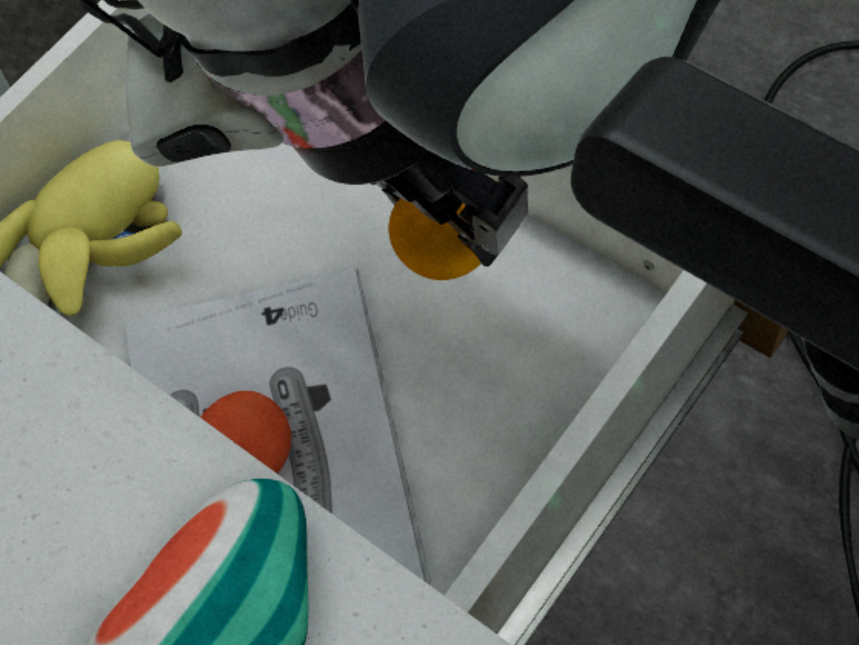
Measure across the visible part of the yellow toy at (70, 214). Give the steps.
Real size ≈ 6.4 cm
Edge pixels: (47, 183), (108, 266)
Size in pixels = √((108 − 47)² + (266 − 183)²) = 103 px
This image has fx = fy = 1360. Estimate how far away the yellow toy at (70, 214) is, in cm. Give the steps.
Distance from the camera = focal length × real size / size in pixels = 1360 × 6.4 / 103 = 84.5 cm
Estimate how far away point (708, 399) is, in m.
1.516
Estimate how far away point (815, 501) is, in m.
1.443
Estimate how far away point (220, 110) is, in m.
0.531
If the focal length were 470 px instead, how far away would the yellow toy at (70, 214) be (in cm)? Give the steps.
Distance from the camera = focal length × real size / size in pixels = 470 × 6.4 / 103 = 29.2 cm
